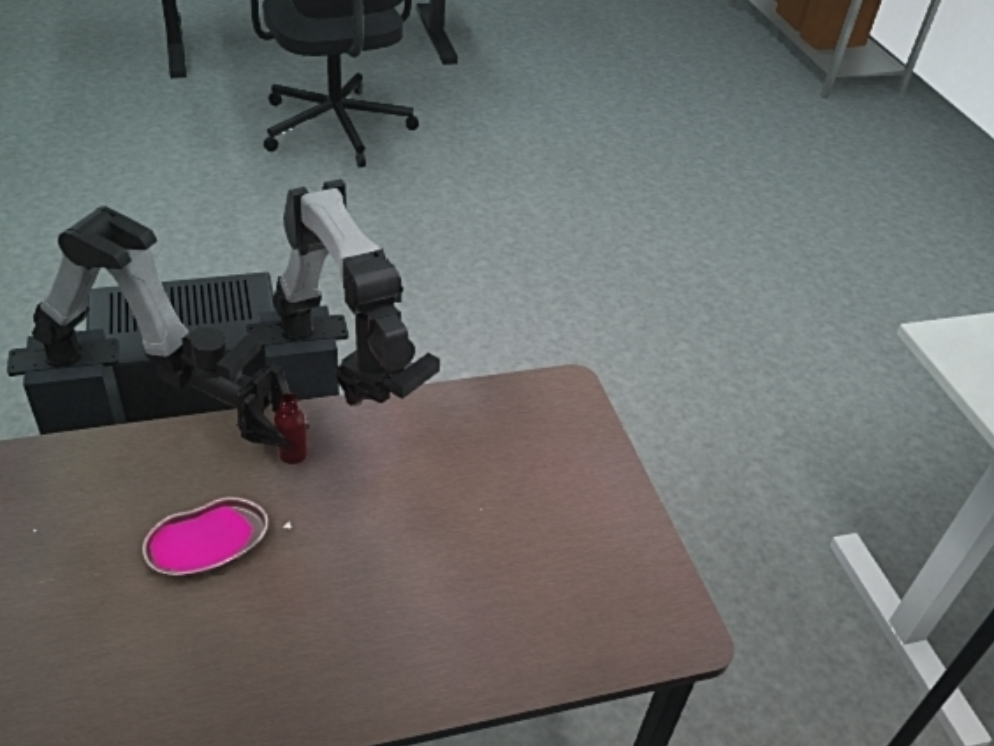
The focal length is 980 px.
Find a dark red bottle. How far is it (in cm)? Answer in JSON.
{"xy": [298, 433], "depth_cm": 167.6}
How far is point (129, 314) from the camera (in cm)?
211.9
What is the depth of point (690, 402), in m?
3.00
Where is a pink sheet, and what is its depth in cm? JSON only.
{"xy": [219, 528], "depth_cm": 161.2}
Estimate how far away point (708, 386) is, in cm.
305.4
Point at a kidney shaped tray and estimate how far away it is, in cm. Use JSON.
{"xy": [240, 504], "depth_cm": 164.2}
